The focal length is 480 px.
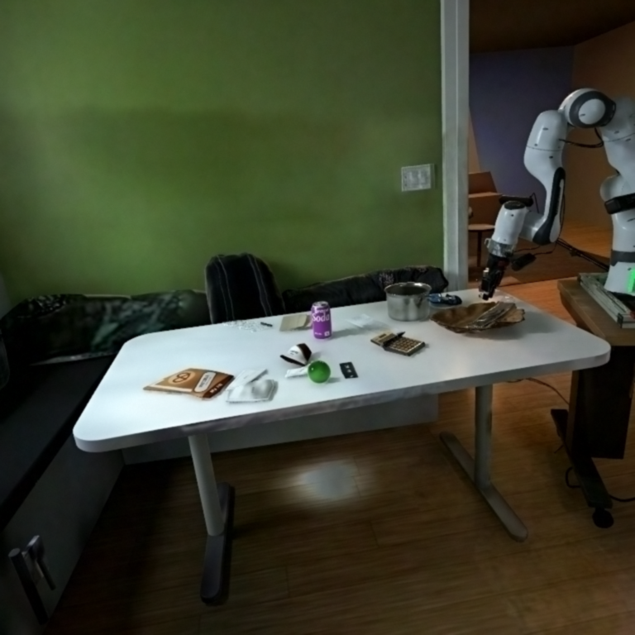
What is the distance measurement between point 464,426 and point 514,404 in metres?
0.355

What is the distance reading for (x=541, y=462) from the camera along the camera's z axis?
6.743 ft

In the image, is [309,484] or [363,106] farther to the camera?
[363,106]

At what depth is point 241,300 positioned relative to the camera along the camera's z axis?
2088 millimetres

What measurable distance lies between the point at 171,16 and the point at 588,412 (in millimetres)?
2389

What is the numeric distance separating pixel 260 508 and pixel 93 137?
181.2 cm

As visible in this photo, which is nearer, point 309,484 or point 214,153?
point 309,484

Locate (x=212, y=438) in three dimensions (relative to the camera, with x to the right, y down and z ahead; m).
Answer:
(-0.515, 0.592, 2.323)

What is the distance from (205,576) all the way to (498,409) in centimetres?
164.3

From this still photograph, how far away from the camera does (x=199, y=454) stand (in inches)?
65.04

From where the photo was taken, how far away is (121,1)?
2.049m

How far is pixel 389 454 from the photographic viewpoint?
86.91 inches

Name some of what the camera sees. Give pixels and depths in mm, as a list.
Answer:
- orange snack bag (200,387): 1343 mm
- white packet (237,394): 1291 mm
- steel pot (407,297): 1698 mm
- purple soda can (322,320): 1618 mm
- wooden plate (461,320): 1654 mm

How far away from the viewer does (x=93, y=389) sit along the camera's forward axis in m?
1.980

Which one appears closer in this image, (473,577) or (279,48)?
(473,577)

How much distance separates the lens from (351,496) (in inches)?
77.19

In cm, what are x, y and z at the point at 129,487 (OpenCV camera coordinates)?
(-85.0, 76.8, 214.8)

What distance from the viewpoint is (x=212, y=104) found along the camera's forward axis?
2220 millimetres
